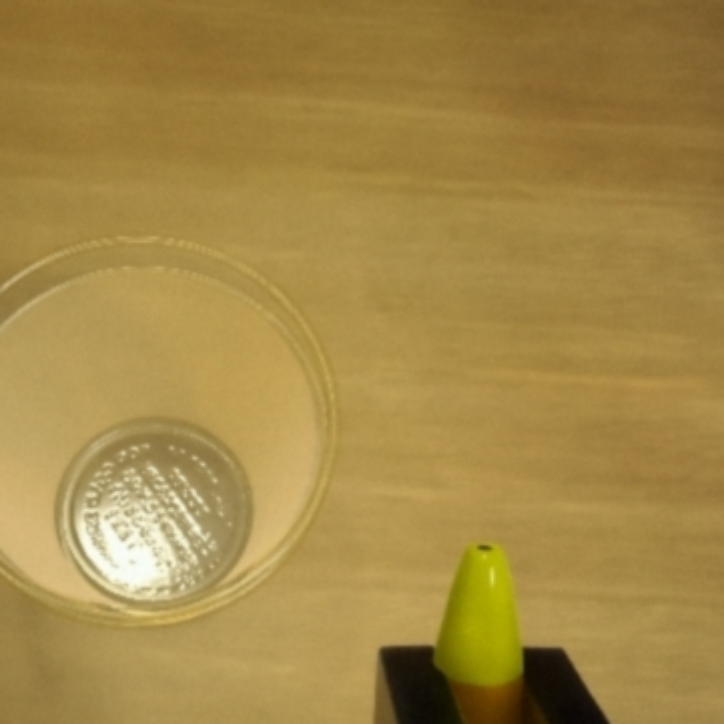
Input: By how much, and which way, is the clear cup near (x=101, y=418) off to the side of the gripper?
Output: 6.4 centimeters to the left
Input: In the approach direction, what's the distance between the fingertips and the clear cup near (x=101, y=418)?
Output: 21.0 centimeters
